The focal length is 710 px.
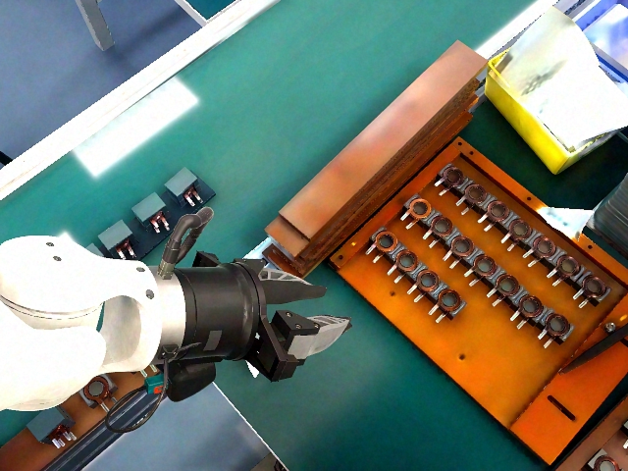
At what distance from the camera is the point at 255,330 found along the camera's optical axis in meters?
0.542

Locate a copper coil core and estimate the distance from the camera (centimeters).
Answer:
[541, 248], 79.4 centimeters

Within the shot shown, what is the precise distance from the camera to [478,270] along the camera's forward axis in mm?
789

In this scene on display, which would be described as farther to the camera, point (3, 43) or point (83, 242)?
point (3, 43)

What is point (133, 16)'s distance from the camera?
6.288ft

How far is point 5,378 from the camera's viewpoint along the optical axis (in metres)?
0.403

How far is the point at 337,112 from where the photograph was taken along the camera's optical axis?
0.902 metres

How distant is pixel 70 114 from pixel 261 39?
1.011m

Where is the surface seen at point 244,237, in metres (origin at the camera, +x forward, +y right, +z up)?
(0.837, -0.082, -0.003)

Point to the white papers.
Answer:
(554, 82)

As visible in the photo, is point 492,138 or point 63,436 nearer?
point 63,436

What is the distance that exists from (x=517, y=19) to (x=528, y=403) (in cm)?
51.5

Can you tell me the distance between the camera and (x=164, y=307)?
497mm

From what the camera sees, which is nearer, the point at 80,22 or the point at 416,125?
the point at 416,125

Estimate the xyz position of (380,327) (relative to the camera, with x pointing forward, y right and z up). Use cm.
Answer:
(79.1, 7.4, -10.2)

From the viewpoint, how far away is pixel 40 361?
1.368 feet

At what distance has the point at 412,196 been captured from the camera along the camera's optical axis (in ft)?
2.699

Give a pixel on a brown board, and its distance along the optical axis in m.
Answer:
(319, 193), 0.762 m

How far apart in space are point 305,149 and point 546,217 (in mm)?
297

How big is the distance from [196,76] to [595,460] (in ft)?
2.138
